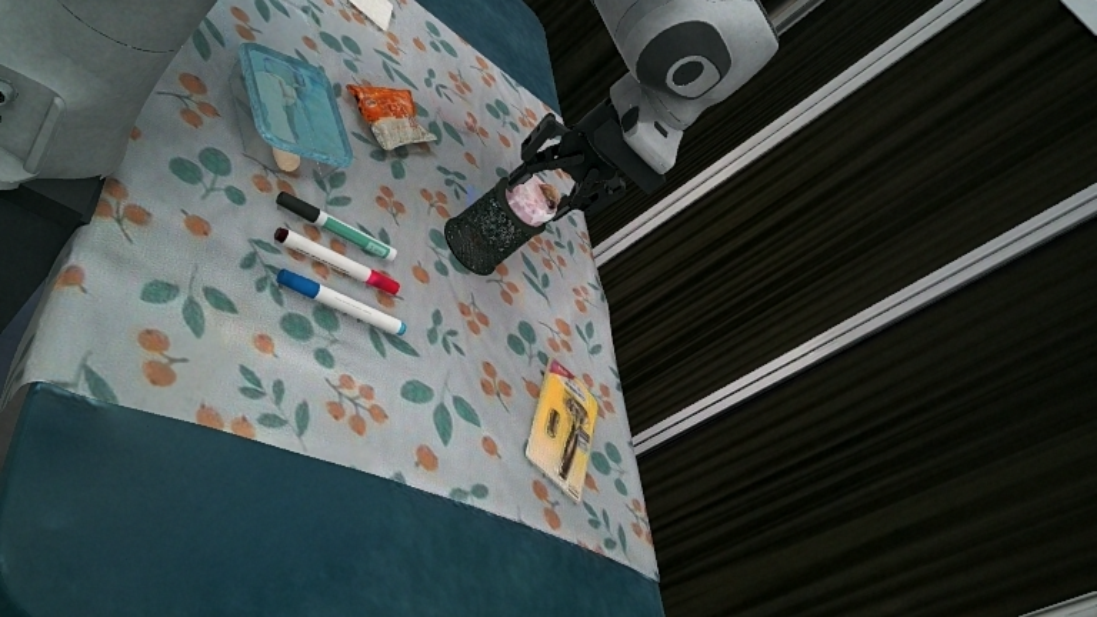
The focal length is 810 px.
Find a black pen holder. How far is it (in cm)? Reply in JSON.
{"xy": [499, 193], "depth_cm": 97.8}
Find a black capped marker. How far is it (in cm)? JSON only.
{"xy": [349, 230], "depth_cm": 86.6}
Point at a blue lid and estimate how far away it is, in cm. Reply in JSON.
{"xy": [299, 124], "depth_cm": 84.8}
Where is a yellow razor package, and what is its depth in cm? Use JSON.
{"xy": [576, 422], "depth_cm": 100.6}
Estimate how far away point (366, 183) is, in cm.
96.1
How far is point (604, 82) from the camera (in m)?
2.05
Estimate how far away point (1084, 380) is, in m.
0.94
